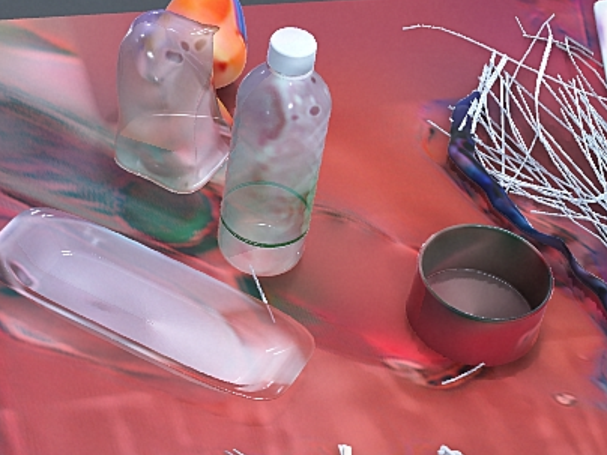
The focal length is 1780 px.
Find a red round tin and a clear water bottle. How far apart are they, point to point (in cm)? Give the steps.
Red round tin: at (468, 278), depth ~ 134.2 cm
Clear water bottle: at (277, 191), depth ~ 125.0 cm
Difference across the image ~ 15.6 cm
Depth difference = 134.2 - 125.0 = 9.2 cm
Total distance = sqrt(difference across the image**2 + depth difference**2) = sqrt(15.6**2 + 9.2**2) = 18.1 cm
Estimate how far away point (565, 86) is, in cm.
147.3
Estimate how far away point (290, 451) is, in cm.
120.7
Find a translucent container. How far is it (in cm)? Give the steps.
Pixel: (163, 57)
Edge pixels: (172, 192), (175, 13)
Apparent span = sqrt((175 - 172)**2 + (192 - 13)**2) = 179 px
True span ~ 13.6 cm
Distance = focal length * true span / apparent span = 1780 * 13.6 / 179 = 135.2 cm
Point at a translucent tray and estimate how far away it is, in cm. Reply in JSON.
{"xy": [92, 284], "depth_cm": 128.8}
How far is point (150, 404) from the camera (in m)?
1.220
